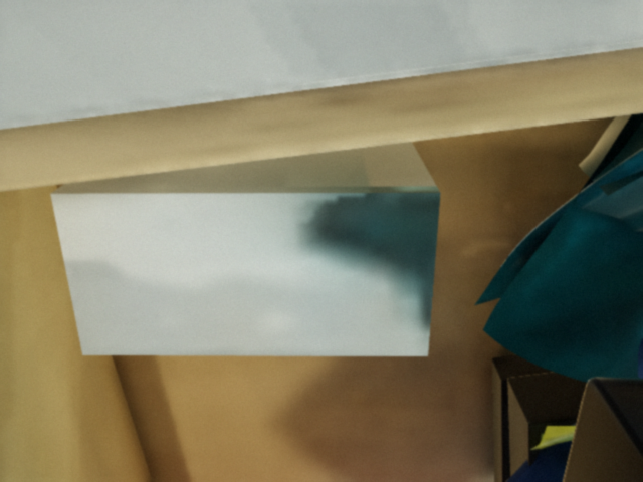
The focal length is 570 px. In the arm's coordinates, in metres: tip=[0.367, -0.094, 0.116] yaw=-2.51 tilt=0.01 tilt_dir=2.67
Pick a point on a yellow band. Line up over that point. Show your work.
Yellow band: at (552, 432)
Where the gripper would land: (256, 268)
Error right in the picture ≈ 0.075 m
Error up in the picture ≈ -0.061 m
Picture right, in the arm's axes = (cos(yaw), sin(yaw)) = (cos(-2.51), sin(-2.51)) = (-0.807, -0.590)
Picture up, in the arm's axes = (-sin(yaw), cos(yaw)) = (0.590, -0.807)
Move = error right × picture right + error up × picture up = 0.075 × (-0.807, -0.590) + (-0.061) × (0.590, -0.807) = (-0.097, 0.005) m
Target = tip + move = (0.367, -0.094) + (-0.097, 0.005) = (0.270, -0.089) m
Length of the move = √((-0.097)² + 0.005²) = 0.097 m
Already lined up (within 0.02 m)? 0.097 ≥ 0.02, so no
